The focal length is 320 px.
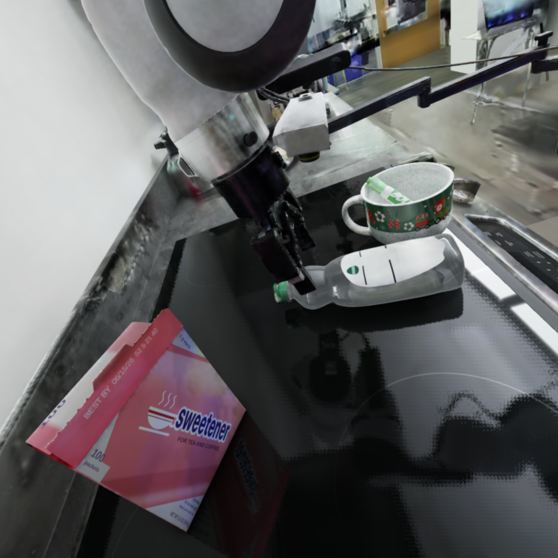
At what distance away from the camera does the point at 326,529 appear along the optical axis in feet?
0.862

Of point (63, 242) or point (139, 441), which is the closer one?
point (139, 441)

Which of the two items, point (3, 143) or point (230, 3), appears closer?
point (230, 3)

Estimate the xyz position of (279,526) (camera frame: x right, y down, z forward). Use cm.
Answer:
(0.0, 21.2, 27.4)

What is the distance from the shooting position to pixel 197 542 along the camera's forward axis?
28.4 centimetres

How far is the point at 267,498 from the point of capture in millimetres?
293

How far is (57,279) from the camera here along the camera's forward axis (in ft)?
1.599

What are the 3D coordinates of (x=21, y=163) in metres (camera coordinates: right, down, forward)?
(-0.396, -0.177, 0.493)

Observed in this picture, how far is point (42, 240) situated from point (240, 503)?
458 millimetres

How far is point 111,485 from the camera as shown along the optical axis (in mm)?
227

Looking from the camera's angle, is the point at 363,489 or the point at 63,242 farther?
the point at 63,242

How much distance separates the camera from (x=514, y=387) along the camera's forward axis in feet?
0.986

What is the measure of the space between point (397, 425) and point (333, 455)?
0.066 metres

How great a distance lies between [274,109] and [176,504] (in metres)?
1.150

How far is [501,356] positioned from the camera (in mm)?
326

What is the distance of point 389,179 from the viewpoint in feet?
1.695

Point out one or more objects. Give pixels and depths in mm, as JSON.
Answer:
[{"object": "pink sweetener box", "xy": [154, 434], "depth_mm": 258}, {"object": "clear plastic bottle", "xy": [387, 283], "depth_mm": 392}]

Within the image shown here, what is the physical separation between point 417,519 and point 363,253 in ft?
0.938
